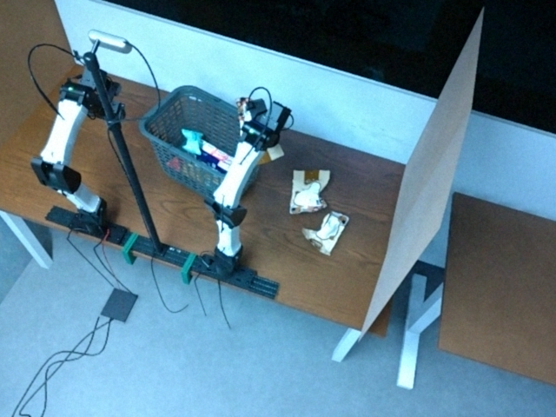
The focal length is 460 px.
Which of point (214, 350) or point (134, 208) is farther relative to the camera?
point (214, 350)

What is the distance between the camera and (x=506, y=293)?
5.657ft

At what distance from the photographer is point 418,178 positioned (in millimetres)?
1578

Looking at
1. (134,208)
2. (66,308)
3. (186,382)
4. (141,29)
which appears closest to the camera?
(134,208)

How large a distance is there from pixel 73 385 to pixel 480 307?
179.8 centimetres

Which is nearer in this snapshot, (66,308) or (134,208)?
(134,208)

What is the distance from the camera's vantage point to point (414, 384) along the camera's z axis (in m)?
2.230

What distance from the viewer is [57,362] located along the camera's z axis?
7.068 feet

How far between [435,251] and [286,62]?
4.481 feet

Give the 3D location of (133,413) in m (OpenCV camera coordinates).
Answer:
(-0.647, 0.916, 2.067)

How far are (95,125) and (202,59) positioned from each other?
0.546 m

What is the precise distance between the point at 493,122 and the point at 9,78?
188.2cm

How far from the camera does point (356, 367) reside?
225.2cm

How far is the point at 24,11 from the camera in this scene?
1789 mm

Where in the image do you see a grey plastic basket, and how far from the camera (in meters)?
[232,110], 1.746 meters

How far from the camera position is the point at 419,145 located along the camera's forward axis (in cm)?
181.5

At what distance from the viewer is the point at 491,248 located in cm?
183.1

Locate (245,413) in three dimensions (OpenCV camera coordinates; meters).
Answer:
(-0.149, 0.943, 2.099)
